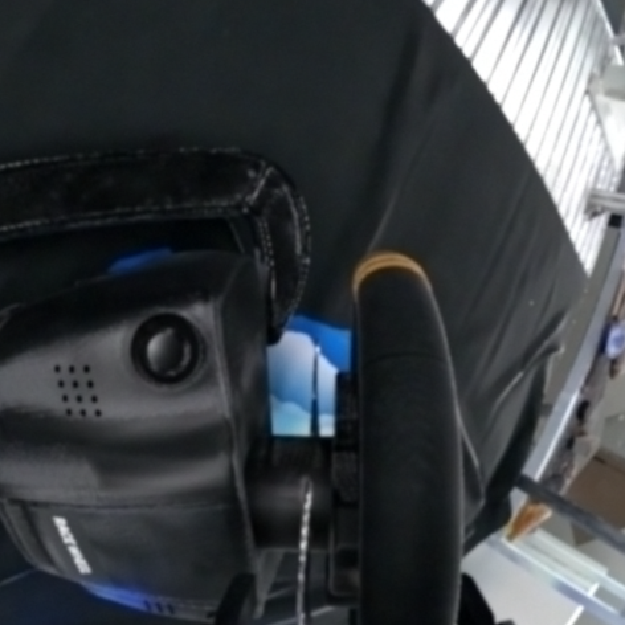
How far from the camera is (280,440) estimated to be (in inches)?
9.32

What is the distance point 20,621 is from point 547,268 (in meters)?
0.830

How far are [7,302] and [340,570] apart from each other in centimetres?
24.7

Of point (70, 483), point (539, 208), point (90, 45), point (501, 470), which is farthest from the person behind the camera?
point (501, 470)

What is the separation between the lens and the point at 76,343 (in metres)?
0.186

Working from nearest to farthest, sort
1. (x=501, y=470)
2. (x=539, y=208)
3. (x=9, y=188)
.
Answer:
(x=9, y=188) → (x=539, y=208) → (x=501, y=470)

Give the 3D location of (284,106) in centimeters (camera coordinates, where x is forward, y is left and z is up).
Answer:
(31.5, 2.3, 16.0)

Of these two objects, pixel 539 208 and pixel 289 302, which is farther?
pixel 539 208

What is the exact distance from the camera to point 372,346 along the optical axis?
14.4cm

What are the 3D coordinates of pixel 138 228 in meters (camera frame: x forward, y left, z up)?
(0.280, 0.118, 0.059)

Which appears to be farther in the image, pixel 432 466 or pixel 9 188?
pixel 9 188

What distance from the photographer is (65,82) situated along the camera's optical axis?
8.79 inches

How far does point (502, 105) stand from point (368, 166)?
0.251 metres

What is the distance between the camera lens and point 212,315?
0.193 meters

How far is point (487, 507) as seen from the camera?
74.7 cm

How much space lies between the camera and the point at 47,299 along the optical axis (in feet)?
0.679

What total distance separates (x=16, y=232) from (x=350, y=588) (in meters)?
0.250

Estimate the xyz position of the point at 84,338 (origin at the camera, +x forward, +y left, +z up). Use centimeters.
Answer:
(18.6, 10.7, -0.9)

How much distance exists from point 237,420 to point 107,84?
8.93 inches

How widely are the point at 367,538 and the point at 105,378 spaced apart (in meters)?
0.138

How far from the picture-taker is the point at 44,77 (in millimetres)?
214

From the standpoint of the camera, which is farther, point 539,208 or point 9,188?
point 539,208

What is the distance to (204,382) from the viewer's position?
19.2 centimetres
